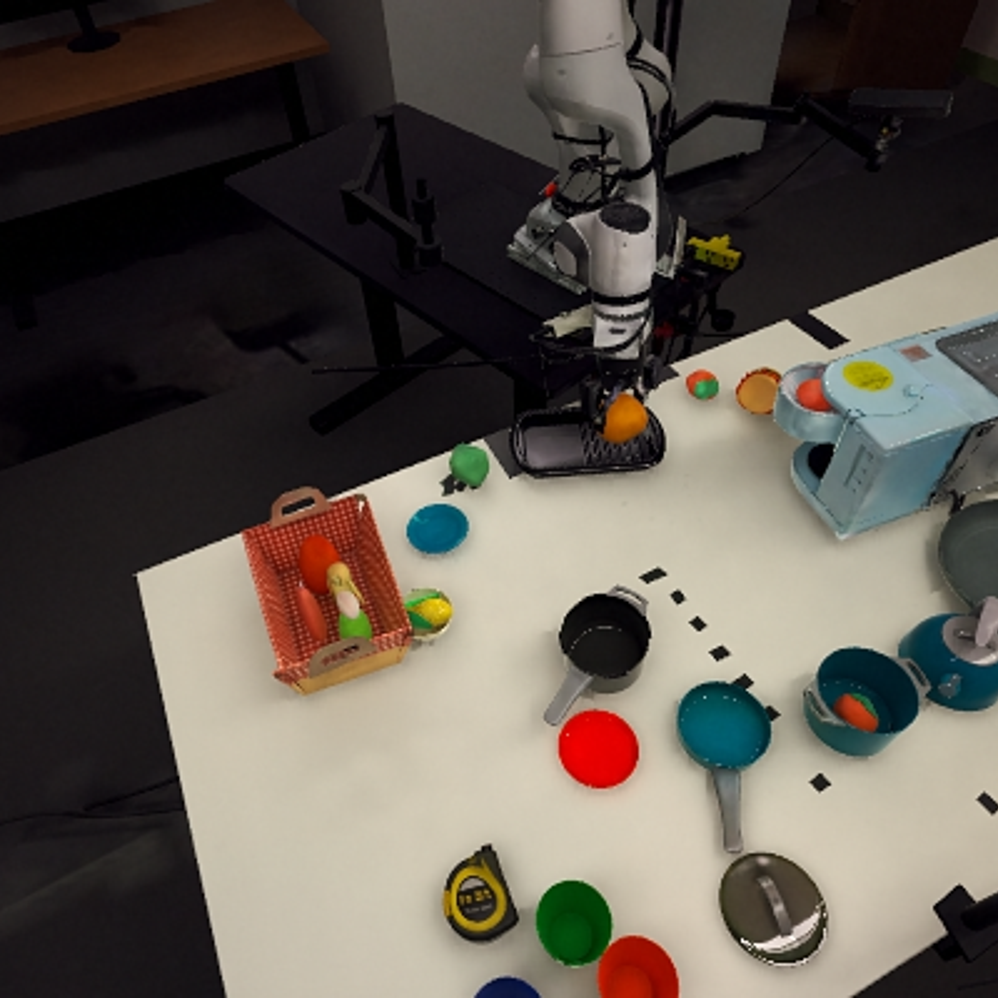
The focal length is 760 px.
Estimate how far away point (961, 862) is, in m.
0.85
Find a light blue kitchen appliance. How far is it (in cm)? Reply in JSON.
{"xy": [899, 395], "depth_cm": 103.4}
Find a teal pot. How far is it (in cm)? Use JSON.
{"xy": [891, 704], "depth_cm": 95.2}
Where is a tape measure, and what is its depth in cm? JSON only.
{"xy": [475, 896], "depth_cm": 81.9}
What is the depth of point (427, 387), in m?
2.58
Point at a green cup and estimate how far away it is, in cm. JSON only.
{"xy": [572, 934], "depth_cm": 82.9}
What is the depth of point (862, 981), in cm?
78.5
